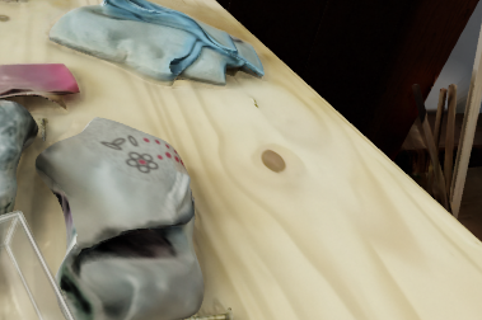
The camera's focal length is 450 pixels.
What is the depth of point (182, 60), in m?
0.370
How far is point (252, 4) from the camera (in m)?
1.261
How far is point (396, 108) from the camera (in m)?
1.622
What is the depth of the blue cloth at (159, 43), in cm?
42.2
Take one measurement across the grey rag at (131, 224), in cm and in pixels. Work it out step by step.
Real span ≈ 5.7 cm
Edges: (66, 236), (194, 213)
Span in the image = √((194 − 66)² + (236 − 213)²) = 130 px
